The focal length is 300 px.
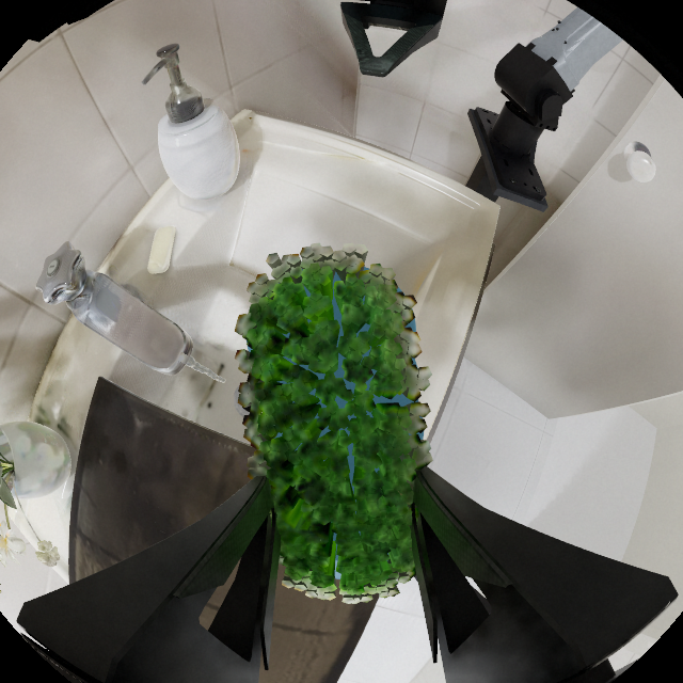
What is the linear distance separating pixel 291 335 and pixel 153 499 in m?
0.199

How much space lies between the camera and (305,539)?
7.9cm

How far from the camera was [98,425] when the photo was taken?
183 mm

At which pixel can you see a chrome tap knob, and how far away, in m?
[65, 282], 0.138 m

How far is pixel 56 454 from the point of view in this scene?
0.526ft

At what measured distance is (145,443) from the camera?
18.6 centimetres

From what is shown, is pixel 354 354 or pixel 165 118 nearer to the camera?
pixel 354 354

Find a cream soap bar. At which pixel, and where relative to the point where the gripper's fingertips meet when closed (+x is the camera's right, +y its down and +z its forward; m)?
(158, 259), offset (-0.169, -0.122, 0.146)

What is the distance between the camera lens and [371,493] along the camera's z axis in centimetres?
8.0

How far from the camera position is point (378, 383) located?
8.5 cm

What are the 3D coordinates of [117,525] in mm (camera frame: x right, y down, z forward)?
(-183, 150, 164)

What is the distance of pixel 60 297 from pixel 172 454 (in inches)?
5.63

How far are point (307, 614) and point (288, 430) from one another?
0.201 meters

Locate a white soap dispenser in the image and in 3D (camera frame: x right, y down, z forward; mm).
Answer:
[208,156], at (-111, -154, 200)

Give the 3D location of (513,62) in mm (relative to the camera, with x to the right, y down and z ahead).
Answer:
(197, -319, 194)

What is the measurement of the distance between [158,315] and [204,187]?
0.450 ft

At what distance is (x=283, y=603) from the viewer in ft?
0.537

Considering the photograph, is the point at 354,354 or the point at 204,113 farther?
the point at 204,113

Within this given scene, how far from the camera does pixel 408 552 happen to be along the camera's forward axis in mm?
77

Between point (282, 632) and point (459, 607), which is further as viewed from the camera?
point (282, 632)
